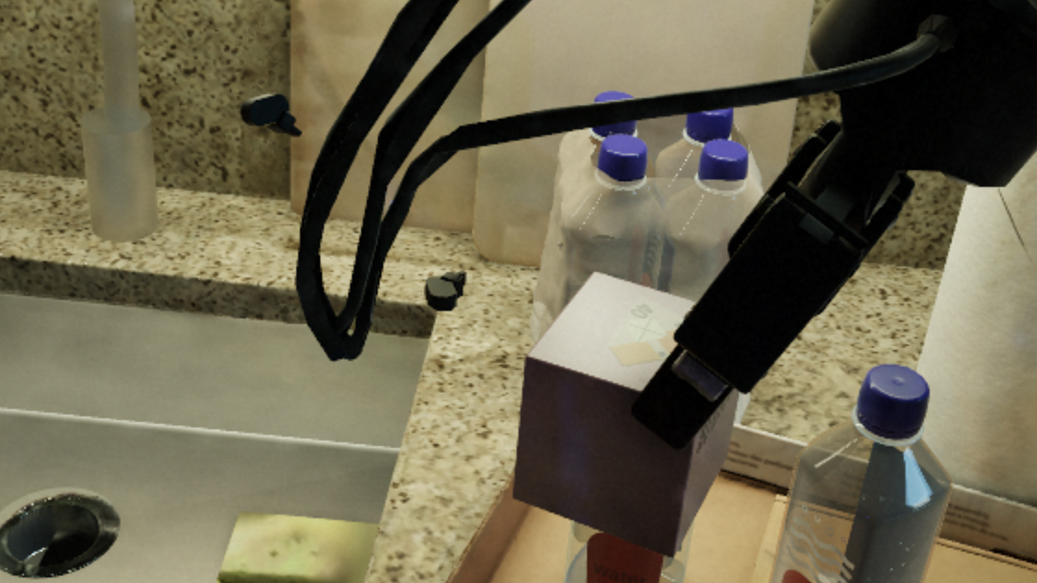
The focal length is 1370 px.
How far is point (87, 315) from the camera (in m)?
1.005
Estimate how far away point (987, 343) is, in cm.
77.9
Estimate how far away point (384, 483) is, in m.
1.025
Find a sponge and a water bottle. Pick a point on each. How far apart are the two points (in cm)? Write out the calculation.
Sponge: at (260, 546), depth: about 95.3 cm
Water bottle: at (845, 495), depth: about 61.8 cm
Offset across the image: about 36.8 cm
Depth offset = 95.3 - 61.8 = 33.5 cm
Straight-line distance = sqrt(offset across the image^2 + depth offset^2) = sqrt(36.8^2 + 33.5^2) = 49.8 cm
